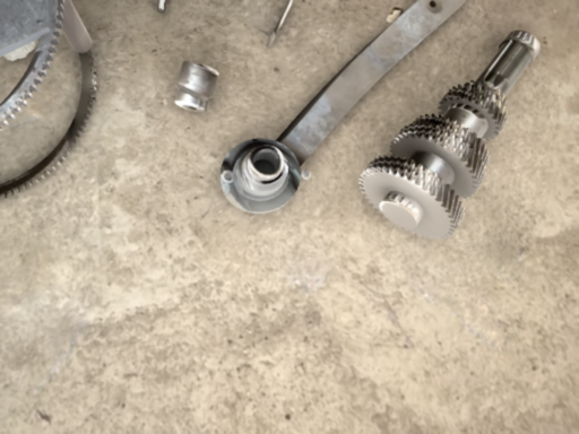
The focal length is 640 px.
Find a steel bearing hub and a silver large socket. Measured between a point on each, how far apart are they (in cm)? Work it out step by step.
Steel bearing hub: at (269, 168), depth ≈ 103.6 cm
Silver large socket: at (192, 79), depth ≈ 106.0 cm
Gap in the image plane ≈ 19.6 cm
Depth gap = 106.0 - 103.6 = 2.4 cm
Straight-line distance = √(gap in the image plane² + depth gap²) = √(19.6² + 2.4²) = 19.7 cm
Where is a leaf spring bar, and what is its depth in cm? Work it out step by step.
Position in the image: (317, 112)
Edges: (355, 55), (379, 80)
Apparent size = √((379 - 355)² + (80 - 55)²) = 35 px
Actual size ≈ 6.2 cm
Depth = focal length × actual size / apparent size = 640 × 6.2 / 35 = 113.4 cm
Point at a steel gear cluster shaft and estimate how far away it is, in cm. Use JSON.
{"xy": [418, 174], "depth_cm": 96.5}
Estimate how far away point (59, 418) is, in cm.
100.3
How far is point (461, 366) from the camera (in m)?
1.093
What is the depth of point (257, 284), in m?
1.076
